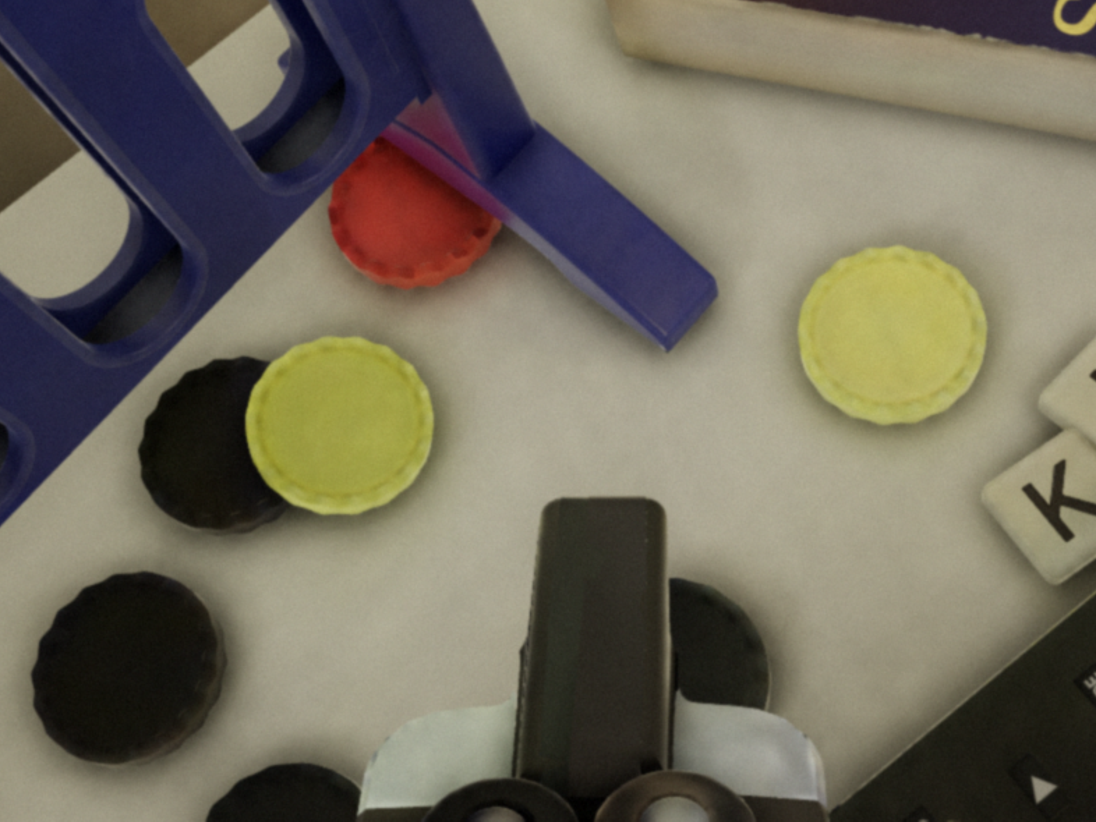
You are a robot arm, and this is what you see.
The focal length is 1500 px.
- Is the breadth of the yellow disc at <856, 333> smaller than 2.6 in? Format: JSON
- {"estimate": true}
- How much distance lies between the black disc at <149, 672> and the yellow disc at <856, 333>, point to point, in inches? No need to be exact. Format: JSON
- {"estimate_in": 5}
